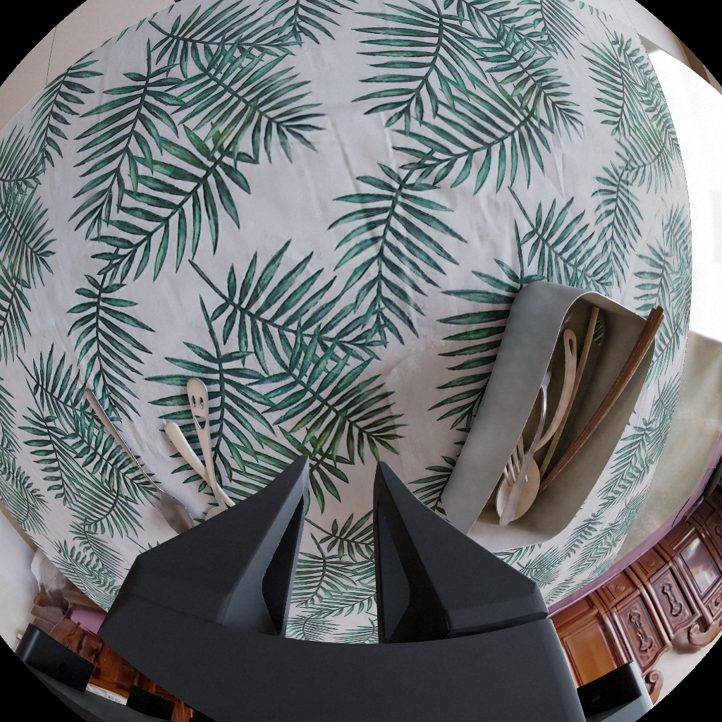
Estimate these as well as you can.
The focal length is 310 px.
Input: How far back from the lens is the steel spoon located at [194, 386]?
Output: approx. 18.8 centimetres
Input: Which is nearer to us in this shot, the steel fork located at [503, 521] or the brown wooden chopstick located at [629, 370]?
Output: the brown wooden chopstick
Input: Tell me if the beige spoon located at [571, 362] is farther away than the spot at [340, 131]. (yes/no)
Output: yes
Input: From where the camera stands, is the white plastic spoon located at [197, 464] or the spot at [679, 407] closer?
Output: the white plastic spoon located at [197, 464]
